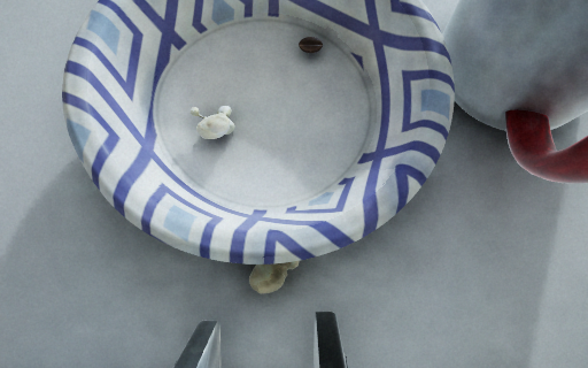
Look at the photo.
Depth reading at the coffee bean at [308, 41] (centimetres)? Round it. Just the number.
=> 17
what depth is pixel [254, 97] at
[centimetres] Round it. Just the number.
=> 17
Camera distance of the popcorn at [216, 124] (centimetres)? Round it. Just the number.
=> 15
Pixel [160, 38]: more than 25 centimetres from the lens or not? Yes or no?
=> no
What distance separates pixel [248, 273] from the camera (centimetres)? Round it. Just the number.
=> 15
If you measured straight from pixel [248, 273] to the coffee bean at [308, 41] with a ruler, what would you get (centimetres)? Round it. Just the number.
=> 11
